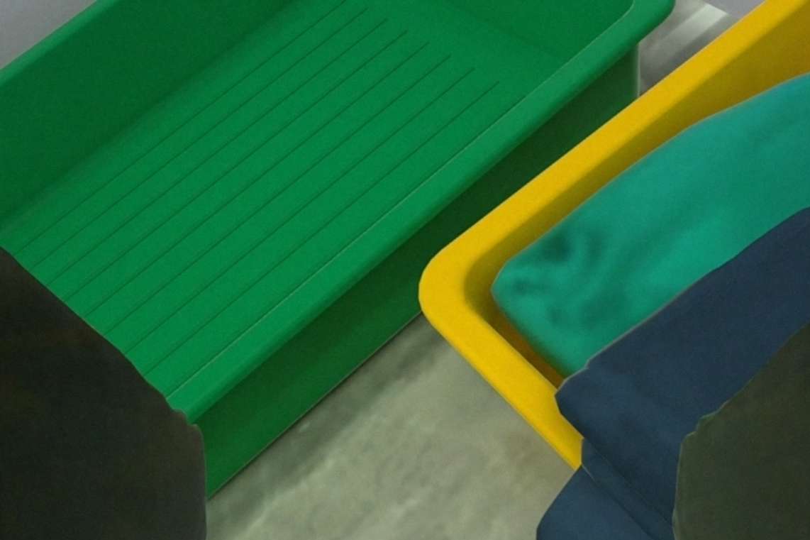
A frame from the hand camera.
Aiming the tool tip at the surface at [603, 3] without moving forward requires 6.1 centimeters right and 2.7 centimeters up.
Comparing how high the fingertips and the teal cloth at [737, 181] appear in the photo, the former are lower.
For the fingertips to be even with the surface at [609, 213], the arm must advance 19.1 centimeters.
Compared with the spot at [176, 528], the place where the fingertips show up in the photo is higher.
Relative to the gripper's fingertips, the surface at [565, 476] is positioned 3.9 centimeters right, 11.8 centimeters down and 18.2 centimeters forward.
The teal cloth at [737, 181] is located 20.5 centimeters from the end effector's fingertips.
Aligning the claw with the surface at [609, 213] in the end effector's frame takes 4.9 centimeters right and 3.0 centimeters down.
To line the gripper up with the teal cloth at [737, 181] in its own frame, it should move 8.5 centimeters right and 1.9 centimeters down.
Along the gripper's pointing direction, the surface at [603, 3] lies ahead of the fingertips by 30.3 centimeters.
